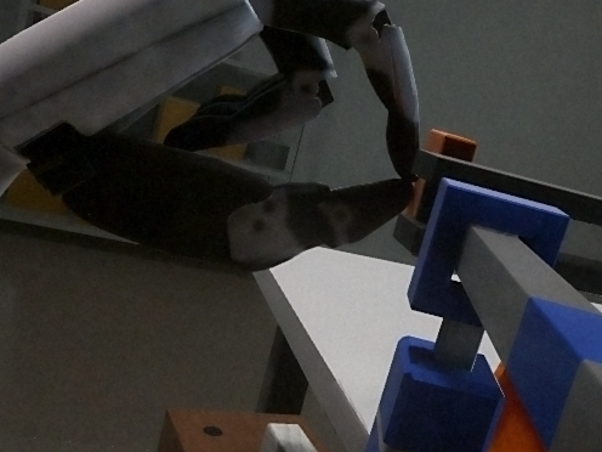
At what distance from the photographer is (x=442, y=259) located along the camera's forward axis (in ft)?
0.38

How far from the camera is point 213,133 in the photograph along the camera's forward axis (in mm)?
228

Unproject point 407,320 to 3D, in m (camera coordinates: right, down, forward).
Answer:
(0.091, 0.080, 0.618)

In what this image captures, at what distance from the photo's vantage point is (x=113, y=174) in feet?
0.71

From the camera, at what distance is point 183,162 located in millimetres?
216

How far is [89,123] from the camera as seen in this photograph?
0.672ft

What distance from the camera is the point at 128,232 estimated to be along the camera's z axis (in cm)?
22.2

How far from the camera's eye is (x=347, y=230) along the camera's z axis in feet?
0.71

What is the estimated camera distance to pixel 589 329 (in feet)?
0.20

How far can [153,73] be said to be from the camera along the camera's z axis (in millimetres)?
199
